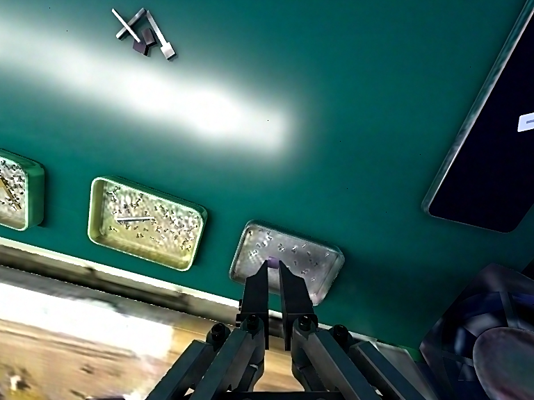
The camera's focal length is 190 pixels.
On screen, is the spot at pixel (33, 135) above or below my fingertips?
above
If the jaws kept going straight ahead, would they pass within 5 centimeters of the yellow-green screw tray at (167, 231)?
no
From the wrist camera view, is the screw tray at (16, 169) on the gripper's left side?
yes
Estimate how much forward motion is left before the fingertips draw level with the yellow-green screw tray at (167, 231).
2.6 centimeters
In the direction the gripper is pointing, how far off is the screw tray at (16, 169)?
2.2 centimeters
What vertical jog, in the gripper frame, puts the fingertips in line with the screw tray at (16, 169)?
up by 7.0 centimeters
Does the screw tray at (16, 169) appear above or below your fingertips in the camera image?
above
